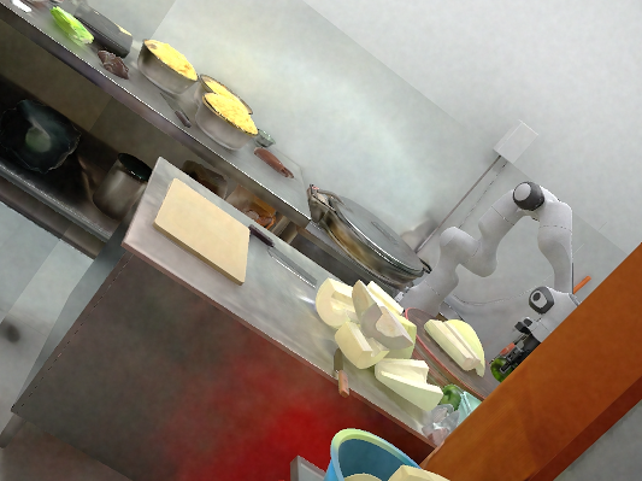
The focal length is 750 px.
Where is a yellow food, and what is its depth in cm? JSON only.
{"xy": [219, 105], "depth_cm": 334.4}
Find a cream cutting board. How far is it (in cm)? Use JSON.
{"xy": [216, 248], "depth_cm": 224.7}
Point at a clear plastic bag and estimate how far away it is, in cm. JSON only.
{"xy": [451, 418], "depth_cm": 220.5}
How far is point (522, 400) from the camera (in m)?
1.951
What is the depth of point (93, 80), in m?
3.106
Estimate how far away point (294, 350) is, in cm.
205.8
